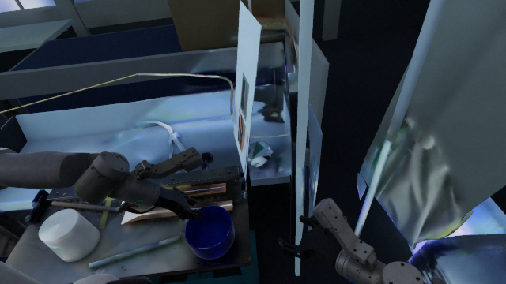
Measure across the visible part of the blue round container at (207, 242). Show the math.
Physical span ≈ 12.8 cm
Opposite edges: (201, 207), (218, 257)
Apparent span = √((218 − 201)² + (257 − 207)²) = 53 px
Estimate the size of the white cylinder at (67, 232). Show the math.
Physical span ≈ 13.6 cm
Opposite edges: (49, 216), (89, 253)
Apparent span = √((89 − 49)² + (253 − 216)²) = 54 px
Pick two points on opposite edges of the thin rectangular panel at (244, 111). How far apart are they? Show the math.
Physical span ≈ 37.8 cm
Opposite edges: (242, 168), (250, 12)
Apparent span = √((250 − 242)² + (168 − 12)²) = 156 px
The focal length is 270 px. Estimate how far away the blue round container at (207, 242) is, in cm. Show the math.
Depth = focal length × physical span ÷ apparent span = 270 × 12.8 ÷ 53 = 65.2 cm
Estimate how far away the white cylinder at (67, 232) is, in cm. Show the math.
Depth = focal length × physical span ÷ apparent span = 270 × 13.6 ÷ 54 = 68.0 cm
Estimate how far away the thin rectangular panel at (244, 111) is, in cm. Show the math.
Depth = focal length × physical span ÷ apparent span = 270 × 37.8 ÷ 156 = 65.4 cm
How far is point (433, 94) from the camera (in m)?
0.719
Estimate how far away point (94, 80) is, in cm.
125.0
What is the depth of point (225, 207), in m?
0.751
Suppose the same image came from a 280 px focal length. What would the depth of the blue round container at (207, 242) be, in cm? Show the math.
Depth = focal length × physical span ÷ apparent span = 280 × 12.8 ÷ 53 = 67.6 cm
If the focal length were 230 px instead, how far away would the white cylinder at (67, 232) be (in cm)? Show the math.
Depth = focal length × physical span ÷ apparent span = 230 × 13.6 ÷ 54 = 57.9 cm
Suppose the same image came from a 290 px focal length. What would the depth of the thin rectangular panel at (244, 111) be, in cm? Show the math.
Depth = focal length × physical span ÷ apparent span = 290 × 37.8 ÷ 156 = 70.3 cm
